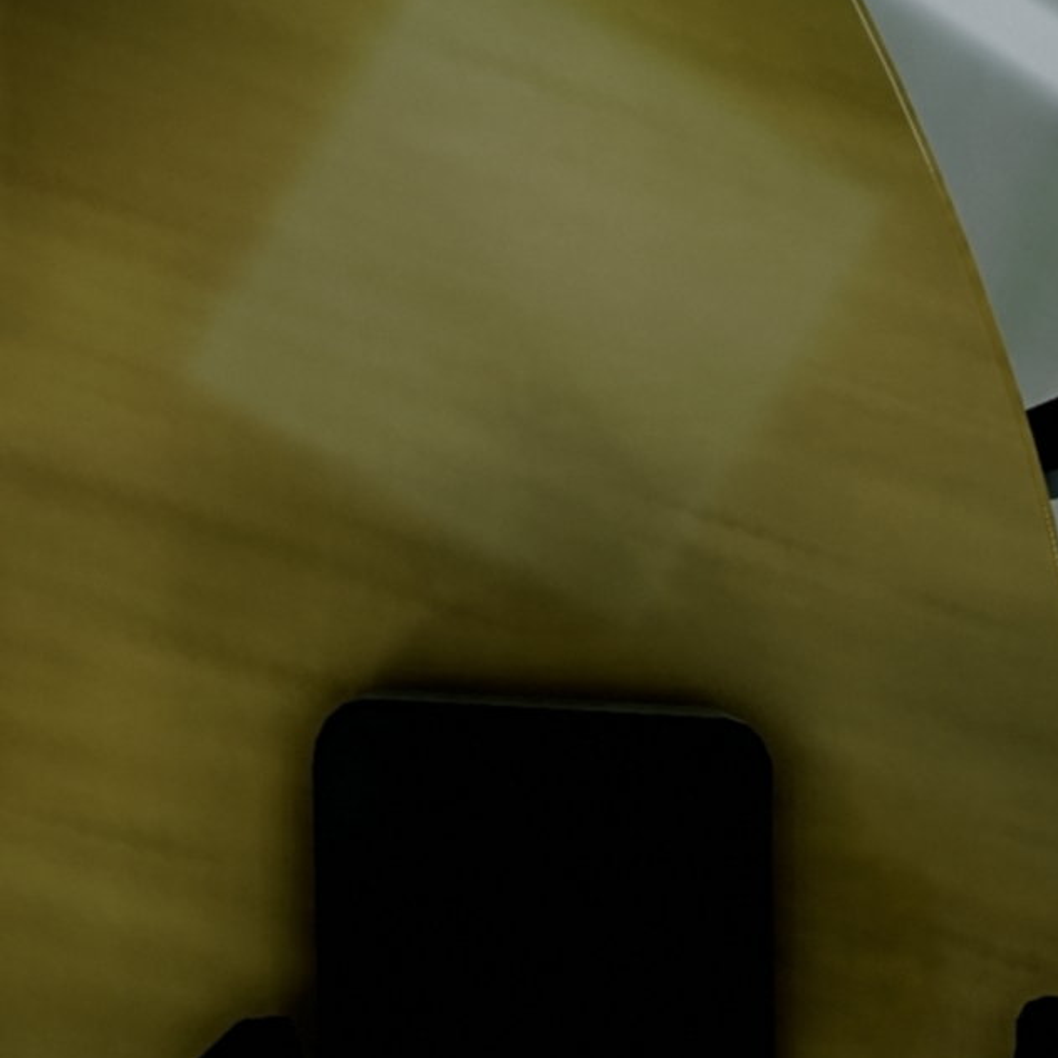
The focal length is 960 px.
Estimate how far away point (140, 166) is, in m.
0.109
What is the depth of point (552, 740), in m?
0.098
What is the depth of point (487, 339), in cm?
11.2
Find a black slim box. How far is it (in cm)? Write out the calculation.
Location: (601, 949)
Edges: (317, 982), (774, 978)
Size in the image = √((774 - 317)² + (982 - 978)²) = 457 px
True size ≈ 4.6 cm
Depth = focal length · true size / size in the image = 960 · 4.6 / 457 = 9.7 cm
